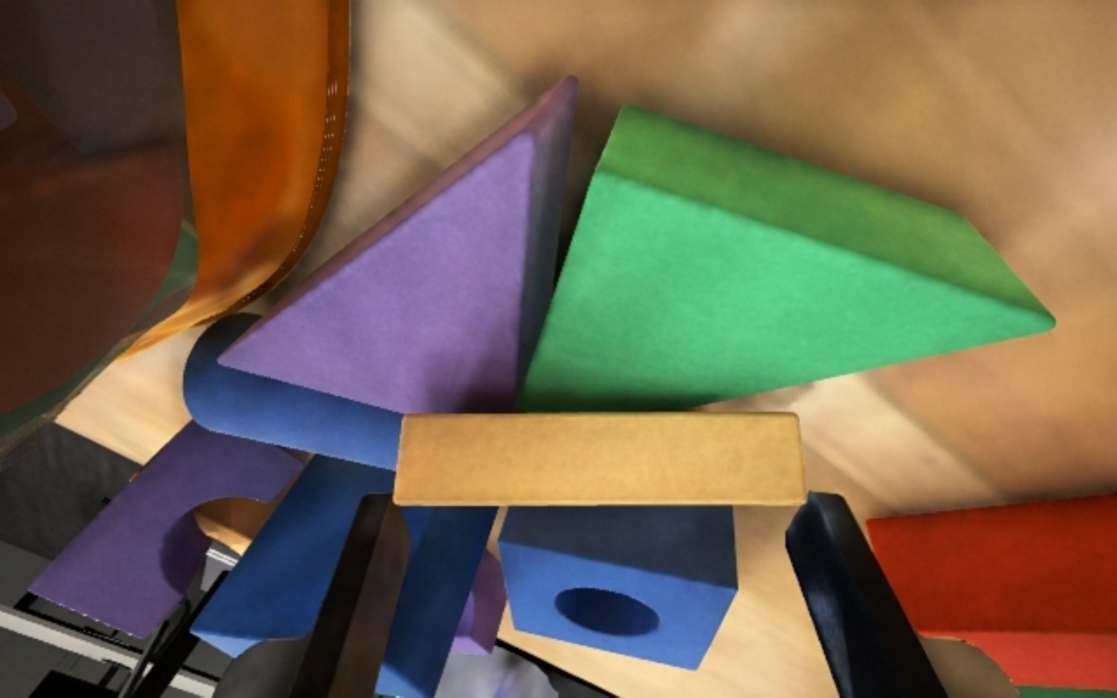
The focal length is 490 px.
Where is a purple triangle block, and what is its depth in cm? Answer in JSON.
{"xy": [407, 318], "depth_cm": 10.1}
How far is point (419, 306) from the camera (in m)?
0.098
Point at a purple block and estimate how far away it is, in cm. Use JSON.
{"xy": [131, 590], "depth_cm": 16.1}
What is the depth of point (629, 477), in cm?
8.7
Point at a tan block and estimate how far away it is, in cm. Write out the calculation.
Position in the image: (538, 452)
Edge pixels: (398, 460), (802, 457)
Size in pixels = √((802 − 398)² + (460 − 457)²) = 404 px
Actual size ≈ 7.3 cm
Depth = focal length × actual size / size in pixels = 490 × 7.3 / 404 = 8.9 cm
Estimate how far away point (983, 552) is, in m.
0.144
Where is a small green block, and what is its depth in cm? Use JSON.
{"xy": [784, 248], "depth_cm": 7.5}
